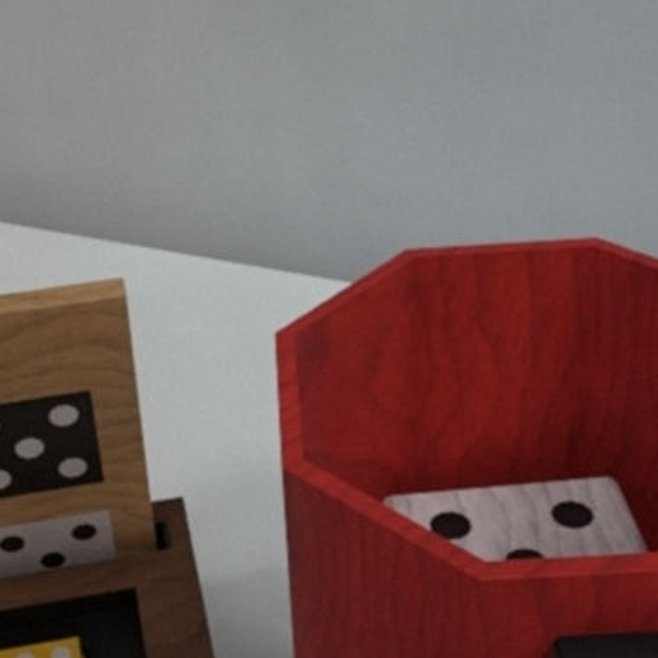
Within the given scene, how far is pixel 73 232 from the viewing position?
54.0 cm

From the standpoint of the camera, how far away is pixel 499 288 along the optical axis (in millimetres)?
261

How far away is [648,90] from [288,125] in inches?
5.00

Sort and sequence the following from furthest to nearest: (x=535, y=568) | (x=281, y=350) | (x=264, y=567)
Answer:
(x=264, y=567), (x=281, y=350), (x=535, y=568)

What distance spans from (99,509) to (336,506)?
117mm

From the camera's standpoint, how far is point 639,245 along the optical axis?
47.5 centimetres

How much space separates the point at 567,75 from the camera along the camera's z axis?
1.430ft

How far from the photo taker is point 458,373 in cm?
27.2

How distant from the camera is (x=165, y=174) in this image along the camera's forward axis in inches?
19.92

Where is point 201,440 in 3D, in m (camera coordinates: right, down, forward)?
(-0.044, 0.039, 0.453)

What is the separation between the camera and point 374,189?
48.6 centimetres

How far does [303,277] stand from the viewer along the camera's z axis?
1.696 ft

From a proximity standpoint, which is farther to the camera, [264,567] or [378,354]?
[264,567]

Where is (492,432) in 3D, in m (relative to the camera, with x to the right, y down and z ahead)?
(0.035, 0.022, 0.281)

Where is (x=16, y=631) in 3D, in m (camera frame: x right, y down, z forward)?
(-0.074, 0.071, 0.304)

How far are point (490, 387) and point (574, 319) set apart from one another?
0.074ft

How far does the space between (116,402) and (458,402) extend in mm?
73

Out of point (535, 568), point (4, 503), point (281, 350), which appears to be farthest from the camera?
point (4, 503)

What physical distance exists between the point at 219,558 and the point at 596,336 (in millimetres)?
188

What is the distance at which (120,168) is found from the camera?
1.673ft

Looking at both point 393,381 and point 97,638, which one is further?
point 97,638

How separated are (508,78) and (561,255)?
19.8 cm

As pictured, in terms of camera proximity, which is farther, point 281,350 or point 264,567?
point 264,567
